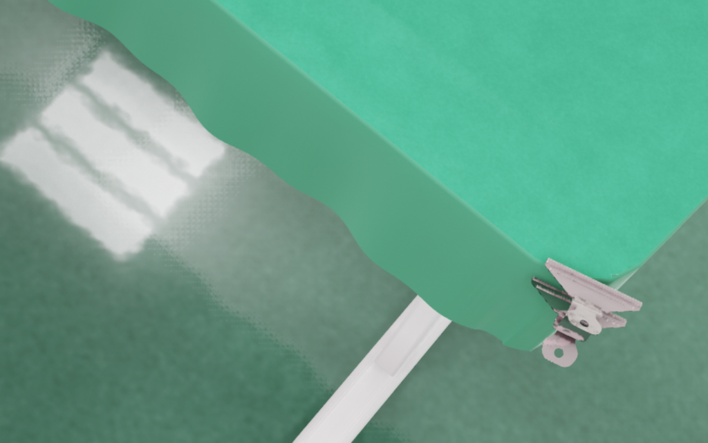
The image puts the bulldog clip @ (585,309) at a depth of 7ft.
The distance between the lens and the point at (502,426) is 9ft.
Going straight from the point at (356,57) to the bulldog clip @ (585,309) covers 1ft.
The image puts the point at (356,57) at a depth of 7ft.
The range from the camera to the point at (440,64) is 7ft.
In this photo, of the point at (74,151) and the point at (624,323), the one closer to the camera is the point at (624,323).
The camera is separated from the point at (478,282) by 7ft.
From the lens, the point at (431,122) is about 7ft away.
